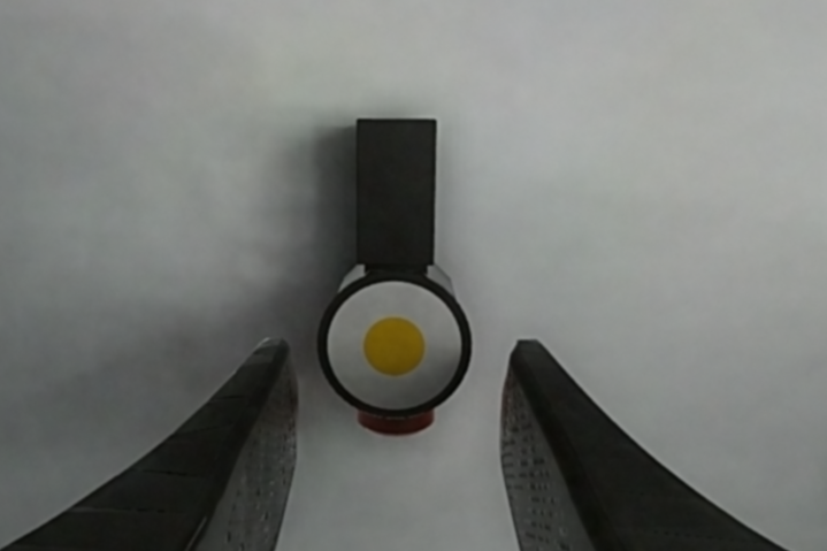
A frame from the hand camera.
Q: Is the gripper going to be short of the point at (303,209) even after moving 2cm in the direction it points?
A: yes
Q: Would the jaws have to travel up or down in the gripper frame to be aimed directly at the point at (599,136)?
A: up
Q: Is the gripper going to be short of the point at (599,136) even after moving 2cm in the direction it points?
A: yes
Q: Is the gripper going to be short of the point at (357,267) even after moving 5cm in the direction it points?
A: no
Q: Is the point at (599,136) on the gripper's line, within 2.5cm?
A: no
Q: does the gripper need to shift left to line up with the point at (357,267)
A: yes
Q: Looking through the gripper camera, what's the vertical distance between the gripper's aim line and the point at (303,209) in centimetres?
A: 1.7cm up
